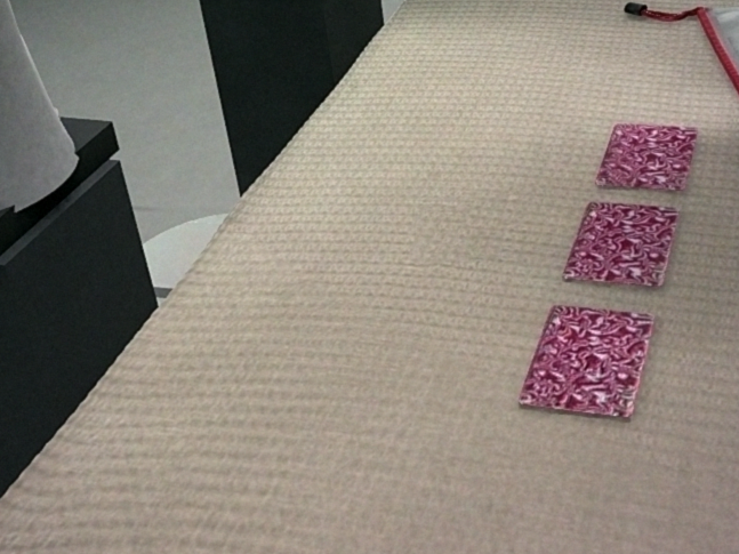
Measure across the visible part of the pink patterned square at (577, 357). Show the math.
True size ≈ 5.8 cm
Opposite edges: (534, 352), (642, 366)
Apparent size = sqrt((642 - 534)^2 + (366 - 352)^2) = 109 px
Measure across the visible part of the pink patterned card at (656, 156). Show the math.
True size ≈ 5.7 cm
Opposite edges: (605, 153), (690, 158)
Apparent size = sqrt((690 - 605)^2 + (158 - 153)^2) = 85 px
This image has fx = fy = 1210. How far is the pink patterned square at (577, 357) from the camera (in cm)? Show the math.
Depth = focal length * true size / apparent size = 1210 * 5.8 / 109 = 64.4 cm
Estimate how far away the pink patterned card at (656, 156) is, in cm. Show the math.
Depth = focal length * true size / apparent size = 1210 * 5.7 / 85 = 81.1 cm
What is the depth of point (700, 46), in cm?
96.5
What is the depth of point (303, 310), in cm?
71.2
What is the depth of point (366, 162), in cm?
85.6
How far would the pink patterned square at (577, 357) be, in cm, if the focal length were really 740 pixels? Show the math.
Depth = focal length * true size / apparent size = 740 * 5.8 / 109 = 39.4 cm
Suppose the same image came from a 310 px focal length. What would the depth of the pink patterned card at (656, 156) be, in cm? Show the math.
Depth = focal length * true size / apparent size = 310 * 5.7 / 85 = 20.8 cm
